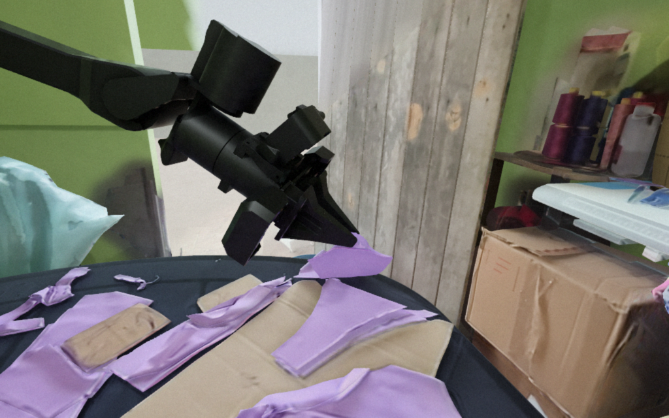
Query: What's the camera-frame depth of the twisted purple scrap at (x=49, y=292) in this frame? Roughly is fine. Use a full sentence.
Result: The distance between the camera and the twisted purple scrap at (x=49, y=292) comes out to 15 inches.
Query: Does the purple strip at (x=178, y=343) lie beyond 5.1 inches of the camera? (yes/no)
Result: Yes
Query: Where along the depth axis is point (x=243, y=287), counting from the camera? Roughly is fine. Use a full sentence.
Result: Relative to the camera, point (x=243, y=287) sits at a depth of 16 inches.
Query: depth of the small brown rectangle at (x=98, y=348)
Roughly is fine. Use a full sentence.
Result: The scene depth at the small brown rectangle at (x=98, y=348) is 12 inches.
